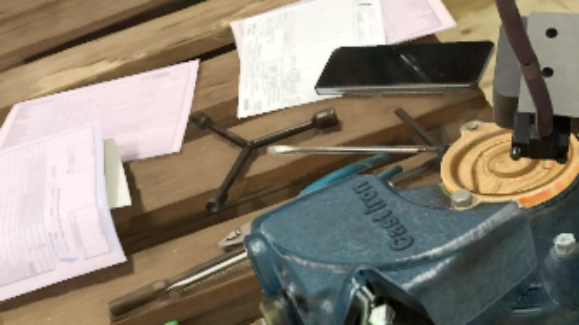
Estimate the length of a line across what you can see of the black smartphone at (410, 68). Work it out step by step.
Physical size ≈ 16.4 cm
Edges: (321, 72), (489, 65)
Size in the image = √((489 − 321)² + (72 − 65)²) = 168 px
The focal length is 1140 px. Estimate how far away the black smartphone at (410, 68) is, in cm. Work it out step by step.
Depth = focal length × physical size ÷ size in the image = 1140 × 16.4 ÷ 168 = 111.3 cm
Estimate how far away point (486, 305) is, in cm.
58.0
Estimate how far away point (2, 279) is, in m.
0.943
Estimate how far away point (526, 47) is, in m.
0.391
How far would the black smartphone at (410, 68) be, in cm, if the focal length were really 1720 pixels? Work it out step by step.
Depth = focal length × physical size ÷ size in the image = 1720 × 16.4 ÷ 168 = 167.9 cm
